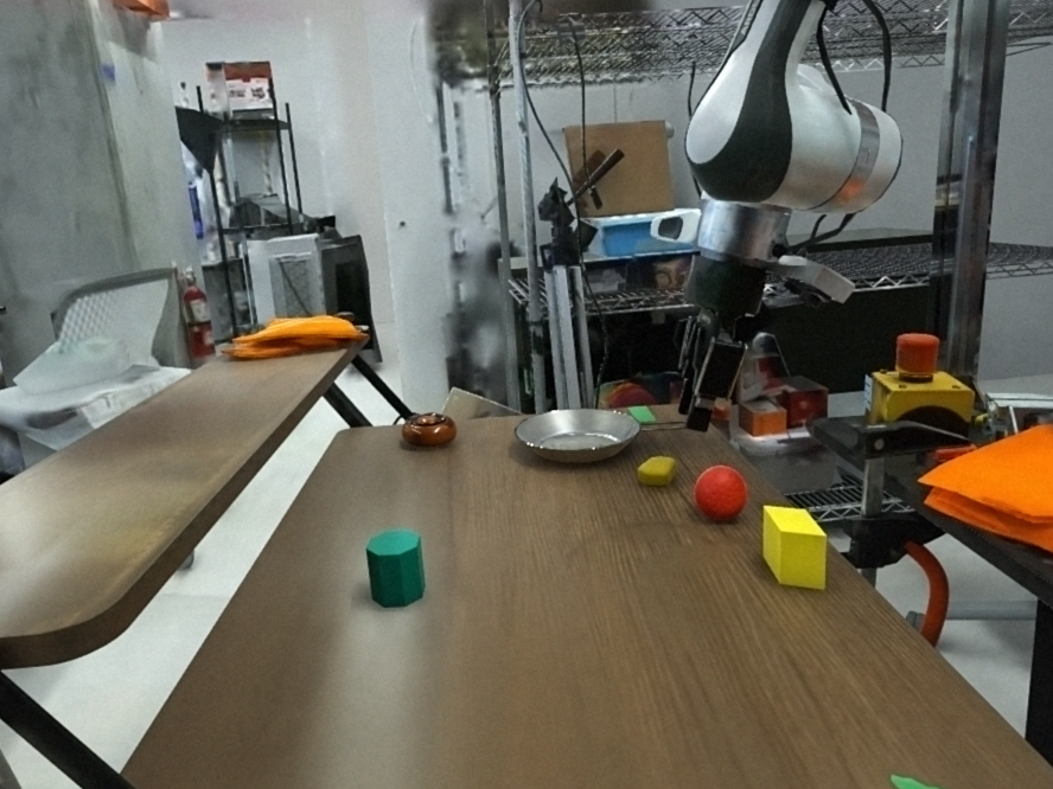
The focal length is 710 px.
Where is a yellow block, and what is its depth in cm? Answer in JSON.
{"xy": [790, 550], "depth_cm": 47.7}
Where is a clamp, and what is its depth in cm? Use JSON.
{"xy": [867, 541], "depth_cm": 64.6}
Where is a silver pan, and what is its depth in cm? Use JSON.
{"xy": [563, 446], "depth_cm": 77.8}
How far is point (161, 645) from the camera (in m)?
1.681
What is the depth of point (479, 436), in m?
0.834
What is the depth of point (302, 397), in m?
0.560
